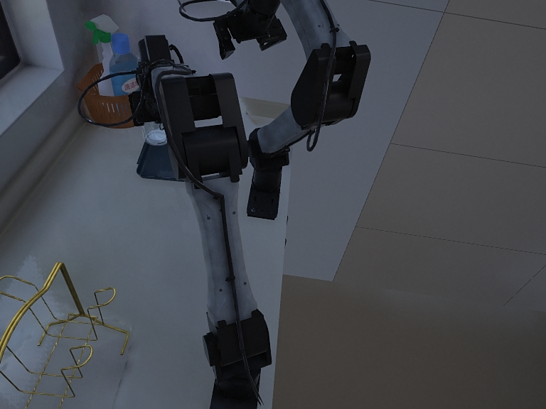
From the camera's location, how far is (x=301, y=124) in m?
0.634

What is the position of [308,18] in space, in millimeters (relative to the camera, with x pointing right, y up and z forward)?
(52, 277, 589)

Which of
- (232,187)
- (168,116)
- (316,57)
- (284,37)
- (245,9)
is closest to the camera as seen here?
(168,116)

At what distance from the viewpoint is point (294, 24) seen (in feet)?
2.057

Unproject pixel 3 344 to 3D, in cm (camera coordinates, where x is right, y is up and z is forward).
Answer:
(-30.0, -15.5, 44.0)

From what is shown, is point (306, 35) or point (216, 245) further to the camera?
point (306, 35)

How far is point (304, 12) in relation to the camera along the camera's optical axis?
59.4 cm

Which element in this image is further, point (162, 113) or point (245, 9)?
point (245, 9)

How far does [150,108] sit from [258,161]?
0.246 meters

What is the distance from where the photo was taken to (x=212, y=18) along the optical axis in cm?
68.6

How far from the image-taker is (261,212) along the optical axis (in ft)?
2.881

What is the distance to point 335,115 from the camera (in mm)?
628

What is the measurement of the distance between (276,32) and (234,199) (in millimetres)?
462

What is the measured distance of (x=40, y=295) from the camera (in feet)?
1.650

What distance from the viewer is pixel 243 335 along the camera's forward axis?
0.529 metres

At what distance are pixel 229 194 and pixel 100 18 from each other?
70.3 centimetres

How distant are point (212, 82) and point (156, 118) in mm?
367
